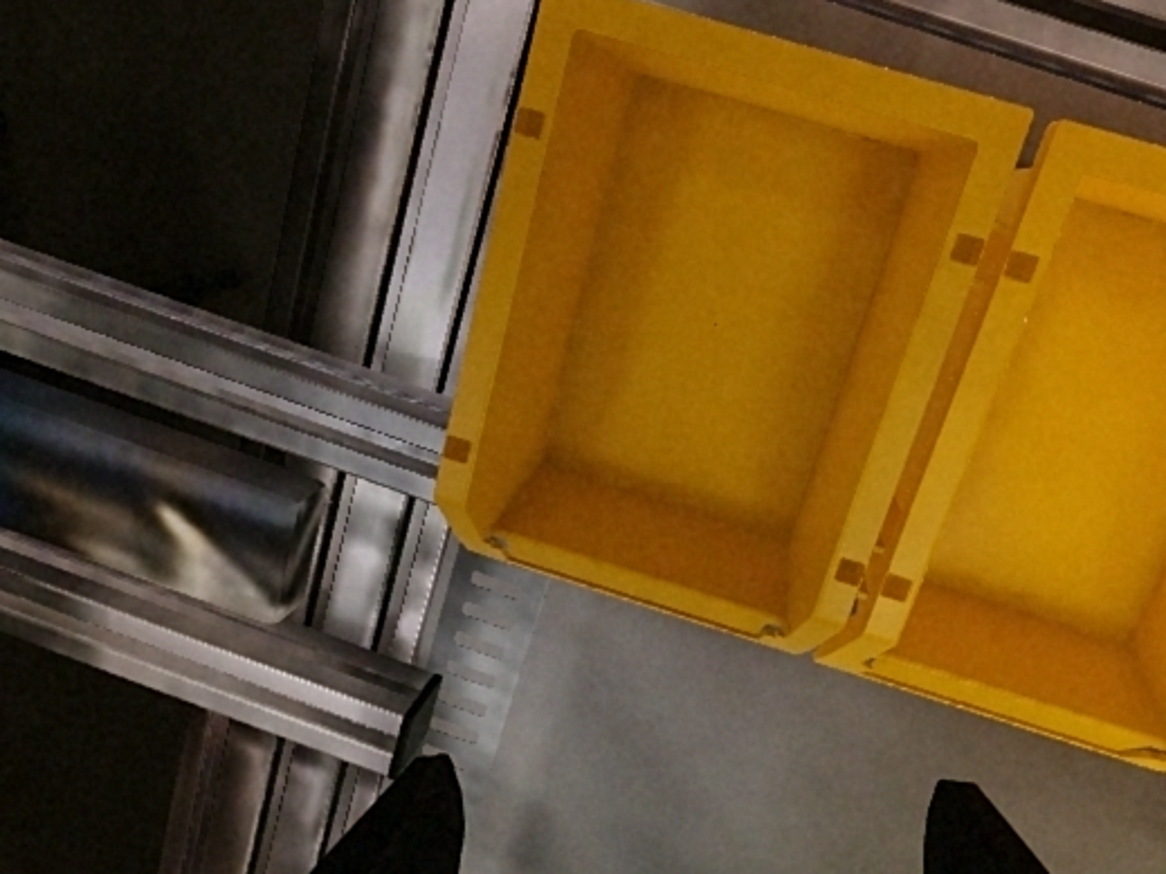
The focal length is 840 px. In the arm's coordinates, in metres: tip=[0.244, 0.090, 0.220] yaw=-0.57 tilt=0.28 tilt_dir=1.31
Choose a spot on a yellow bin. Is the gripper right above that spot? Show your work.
Yellow bin: pixel (663, 369)
Going straight down, the gripper lands at: (756, 391)
Error right in the image ≈ -0.033 m
Error up in the image ≈ 0.006 m
Image right, in the arm's axes = (cos(yaw), sin(yaw)) = (cos(-0.57), sin(-0.57)) = (0.842, -0.540)
Image up, in the arm's axes = (-sin(yaw), cos(yaw)) = (0.540, 0.842)
Move = error right × image right + error up × image up = -0.033 × (0.842, -0.540) + 0.006 × (0.540, 0.842) = (-0.025, 0.023) m
Target = tip + move = (0.244, 0.090) + (-0.025, 0.023) = (0.219, 0.113) m
Length of the move = √((-0.025)² + 0.023²) = 0.034 m
Lined up (within 0.02 m)? 0.034 ≥ 0.02, so no
